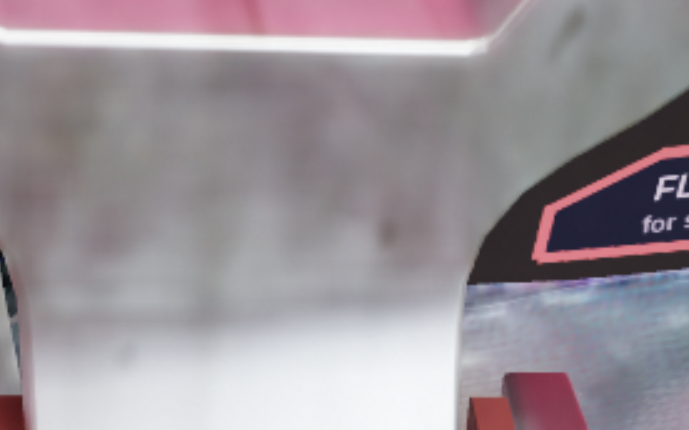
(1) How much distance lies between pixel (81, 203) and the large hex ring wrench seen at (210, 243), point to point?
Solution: 0.7 cm
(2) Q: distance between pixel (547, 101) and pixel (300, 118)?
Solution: 1.2 cm
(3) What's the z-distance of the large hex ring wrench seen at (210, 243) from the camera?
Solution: 7.0 cm
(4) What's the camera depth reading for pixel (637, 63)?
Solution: 6.8 cm
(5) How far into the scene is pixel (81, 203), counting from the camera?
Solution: 6.7 cm
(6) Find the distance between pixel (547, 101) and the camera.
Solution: 6.9 cm
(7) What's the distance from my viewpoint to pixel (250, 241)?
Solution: 7.0 cm
